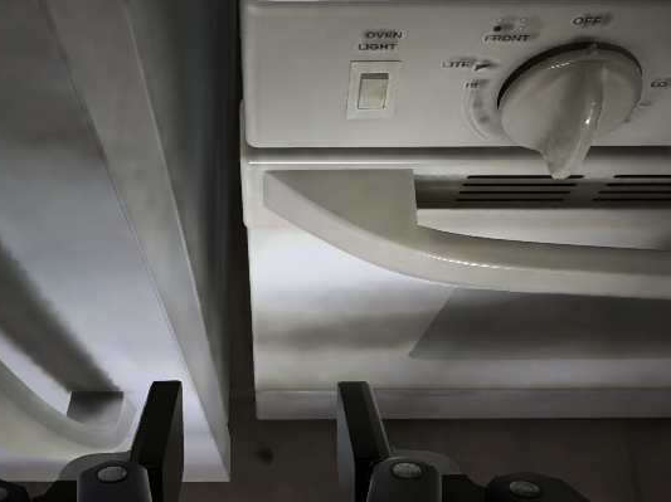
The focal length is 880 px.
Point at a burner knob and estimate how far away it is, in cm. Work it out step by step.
Location: (592, 96)
Opposite edges: (520, 145), (618, 46)
Apparent size = sqrt((618 - 520)**2 + (145 - 46)**2) = 139 px
Actual size ~ 5.0 cm
Depth = focal length * actual size / apparent size = 880 * 5.0 / 139 = 31.7 cm
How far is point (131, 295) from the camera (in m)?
0.301
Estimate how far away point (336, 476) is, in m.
1.101
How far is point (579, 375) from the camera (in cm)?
81.4
